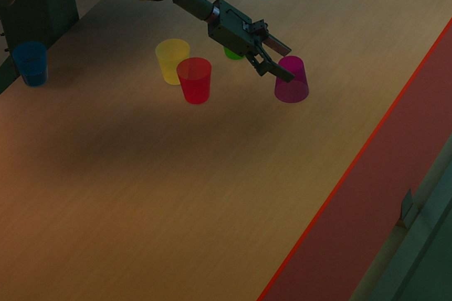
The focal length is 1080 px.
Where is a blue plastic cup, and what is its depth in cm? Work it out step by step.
Location: (36, 68)
Edges: (24, 42), (43, 83)
Span in the image = √((43 − 24)² + (83 − 42)²) = 45 px
Actual span ≈ 10.3 cm
Depth = focal length × actual span ÷ span in the image = 1080 × 10.3 ÷ 45 = 247.2 cm
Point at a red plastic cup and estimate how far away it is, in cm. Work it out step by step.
Location: (191, 84)
Edges: (193, 57), (193, 104)
Span in the image = 104 − 57 = 47 px
Actual span ≈ 10.4 cm
Depth = focal length × actual span ÷ span in the image = 1080 × 10.4 ÷ 47 = 239.0 cm
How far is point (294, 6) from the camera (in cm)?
262.7
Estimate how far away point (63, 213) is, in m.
2.185
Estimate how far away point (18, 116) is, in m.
2.407
